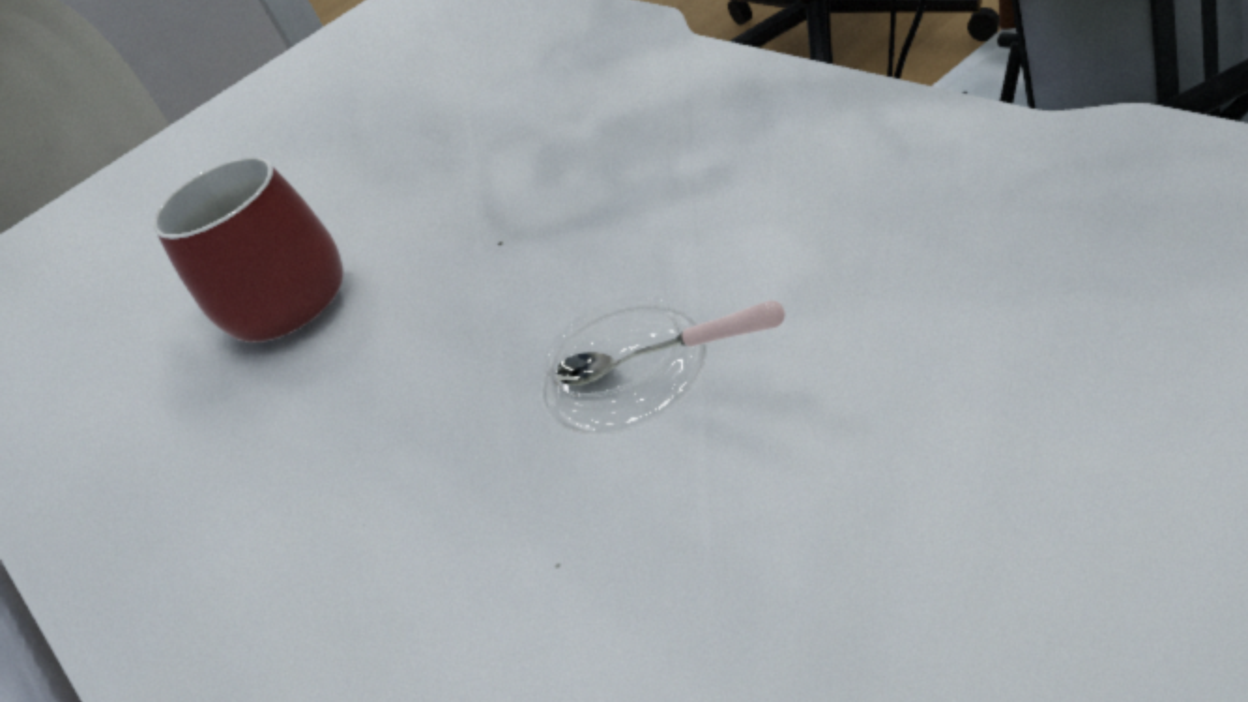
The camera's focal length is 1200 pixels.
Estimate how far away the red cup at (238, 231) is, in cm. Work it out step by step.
Real span ≈ 11.9 cm
Edges: (200, 174), (302, 327)
Span in pixels = √((302 − 200)² + (327 − 174)²) = 184 px
Depth = focal length × real span ÷ span in pixels = 1200 × 11.9 ÷ 184 = 77.6 cm
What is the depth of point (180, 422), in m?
0.741
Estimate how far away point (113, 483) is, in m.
0.716
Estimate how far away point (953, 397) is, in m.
0.551
